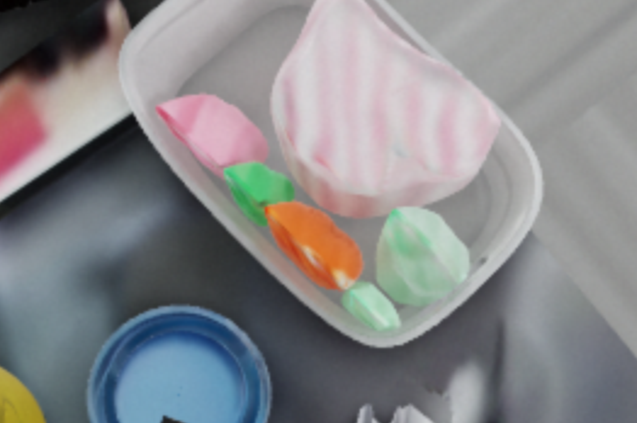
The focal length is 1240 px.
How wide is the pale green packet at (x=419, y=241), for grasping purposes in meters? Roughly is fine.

0.05 m.

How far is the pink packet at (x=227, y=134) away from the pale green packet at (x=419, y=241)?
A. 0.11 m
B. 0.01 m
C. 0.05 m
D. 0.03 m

A

